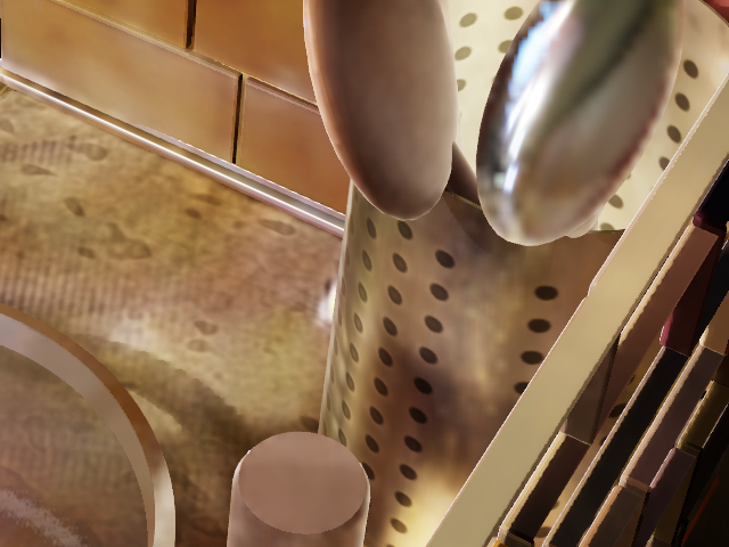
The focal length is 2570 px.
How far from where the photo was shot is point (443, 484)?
0.759 metres

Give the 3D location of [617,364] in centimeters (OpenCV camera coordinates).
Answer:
(5.5, 2.0, 56.0)

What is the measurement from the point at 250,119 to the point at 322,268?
5.8cm

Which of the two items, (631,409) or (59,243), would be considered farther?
(59,243)

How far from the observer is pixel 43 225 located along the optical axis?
2.950 ft

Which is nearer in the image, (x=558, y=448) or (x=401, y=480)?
(x=558, y=448)

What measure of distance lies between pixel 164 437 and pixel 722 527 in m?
0.221

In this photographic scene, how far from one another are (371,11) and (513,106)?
0.075 m

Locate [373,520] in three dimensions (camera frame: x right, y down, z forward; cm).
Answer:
(0.3, 7.6, 79.2)

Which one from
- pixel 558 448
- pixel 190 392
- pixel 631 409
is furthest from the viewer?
pixel 190 392

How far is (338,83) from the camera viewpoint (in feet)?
1.985

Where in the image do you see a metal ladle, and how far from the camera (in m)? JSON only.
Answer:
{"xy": [576, 125], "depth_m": 0.550}

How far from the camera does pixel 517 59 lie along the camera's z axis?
0.556 metres

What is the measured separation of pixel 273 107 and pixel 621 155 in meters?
0.335

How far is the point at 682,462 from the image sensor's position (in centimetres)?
73.1

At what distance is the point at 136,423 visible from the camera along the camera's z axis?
2.556ft

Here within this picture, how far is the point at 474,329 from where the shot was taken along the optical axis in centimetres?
70.7

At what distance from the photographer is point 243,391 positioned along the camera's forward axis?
85.8cm
